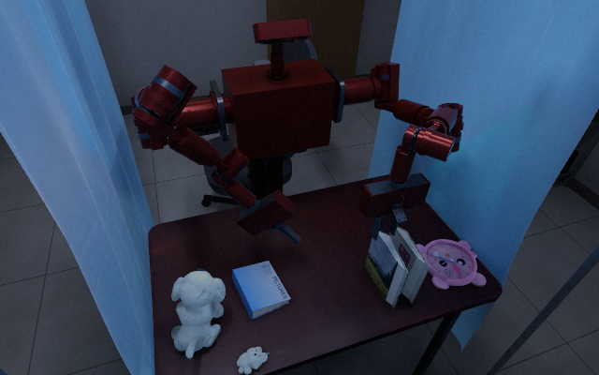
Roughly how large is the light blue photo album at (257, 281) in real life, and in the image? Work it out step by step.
True size ≈ 15.6 cm
Endpoints: (250, 265), (271, 311)
Apparent size = √((271 − 250)² + (311 − 265)²) = 51 px
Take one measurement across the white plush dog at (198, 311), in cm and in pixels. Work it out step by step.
True size ≈ 20.3 cm
Endpoints: (198, 268), (198, 349)
Apparent size = 349 − 268 = 81 px
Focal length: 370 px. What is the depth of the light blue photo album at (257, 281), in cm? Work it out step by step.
Depth = focal length × true size ÷ apparent size = 370 × 15.6 ÷ 51 = 113.2 cm
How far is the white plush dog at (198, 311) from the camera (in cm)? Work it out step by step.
Depth = focal length × true size ÷ apparent size = 370 × 20.3 ÷ 81 = 92.7 cm
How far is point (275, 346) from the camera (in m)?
1.008
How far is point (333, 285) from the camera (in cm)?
115.7
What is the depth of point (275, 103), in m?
1.068
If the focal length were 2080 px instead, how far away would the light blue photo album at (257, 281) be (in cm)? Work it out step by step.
Depth = focal length × true size ÷ apparent size = 2080 × 15.6 ÷ 51 = 636.2 cm
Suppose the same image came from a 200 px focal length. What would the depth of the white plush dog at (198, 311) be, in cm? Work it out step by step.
Depth = focal length × true size ÷ apparent size = 200 × 20.3 ÷ 81 = 50.1 cm
